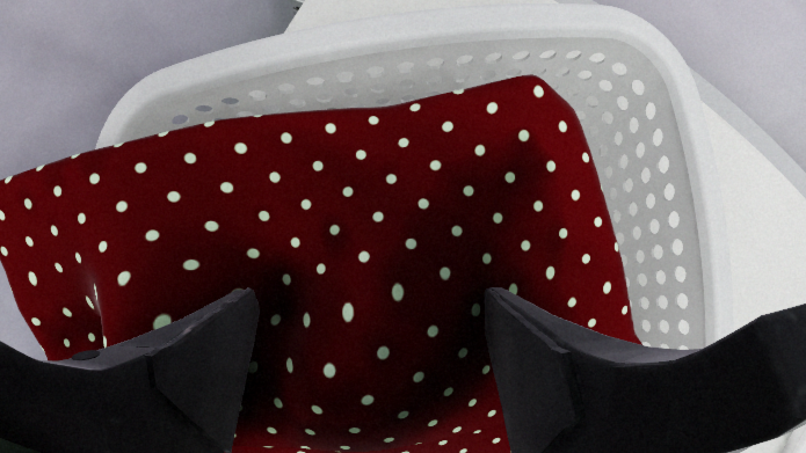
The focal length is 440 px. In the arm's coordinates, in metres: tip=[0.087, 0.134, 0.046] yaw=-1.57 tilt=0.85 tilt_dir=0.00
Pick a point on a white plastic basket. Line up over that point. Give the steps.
White plastic basket: pixel (662, 64)
Going straight down, the gripper lands at: (370, 279)
Gap right in the picture ≈ 0.130 m
Gap up in the picture ≈ 0.085 m
Picture right, in the arm's axes = (cos(yaw), sin(yaw)) = (cos(-1.57), sin(-1.57)) = (0.001, -1.000)
Picture up, in the arm's axes = (-sin(yaw), cos(yaw)) = (1.000, 0.001)
Move = gap right · picture right + gap up · picture up = 0.130 · (0.001, -1.000) + 0.085 · (1.000, 0.001) = (0.085, -0.130) m
New position = tip + move = (0.087, 0.134) + (0.085, -0.130) = (0.172, 0.004) m
Length of the move = √(0.085² + (-0.130)²) = 0.155 m
Lined up already (within 0.02 m)? 0.155 ≥ 0.02, so no
